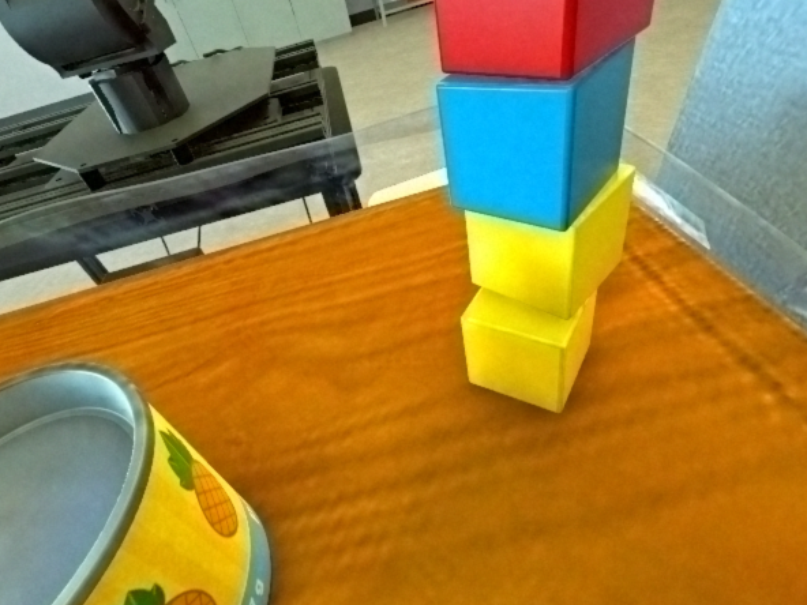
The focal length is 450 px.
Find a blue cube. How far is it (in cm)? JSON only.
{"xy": [532, 124], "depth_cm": 8.2}
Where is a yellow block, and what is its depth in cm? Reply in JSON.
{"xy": [582, 256], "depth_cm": 10.4}
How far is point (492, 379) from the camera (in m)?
0.134
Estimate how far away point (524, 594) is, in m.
0.098
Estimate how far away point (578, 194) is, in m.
0.091
